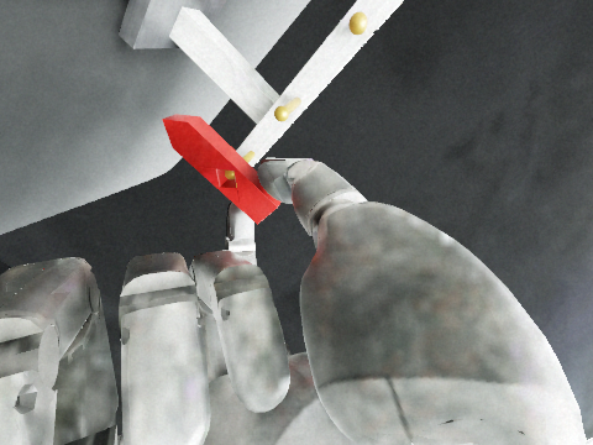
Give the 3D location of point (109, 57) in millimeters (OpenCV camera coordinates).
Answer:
(-90, -80, 126)

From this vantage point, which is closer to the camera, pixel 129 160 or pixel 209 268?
pixel 209 268

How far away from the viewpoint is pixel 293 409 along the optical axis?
0.07m

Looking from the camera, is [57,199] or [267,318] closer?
[267,318]

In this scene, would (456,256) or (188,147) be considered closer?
(456,256)

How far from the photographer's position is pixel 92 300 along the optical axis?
0.220ft

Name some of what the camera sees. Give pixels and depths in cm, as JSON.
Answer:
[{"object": "red tag", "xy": [209, 153], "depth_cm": 12.0}]

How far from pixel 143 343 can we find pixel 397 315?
4.5 centimetres

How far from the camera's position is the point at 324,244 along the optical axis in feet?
0.22

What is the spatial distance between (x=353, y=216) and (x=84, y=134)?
6.79 inches

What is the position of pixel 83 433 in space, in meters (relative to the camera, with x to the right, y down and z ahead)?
(-0.049, 0.049, 0.060)

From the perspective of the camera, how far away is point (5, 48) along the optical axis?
3.43 inches

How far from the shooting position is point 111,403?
0.07m

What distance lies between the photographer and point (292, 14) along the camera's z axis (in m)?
0.29

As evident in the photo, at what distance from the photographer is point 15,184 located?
139 mm

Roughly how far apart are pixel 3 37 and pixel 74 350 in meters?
0.10

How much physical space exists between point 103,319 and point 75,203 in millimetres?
190

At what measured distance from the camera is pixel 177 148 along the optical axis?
123 mm
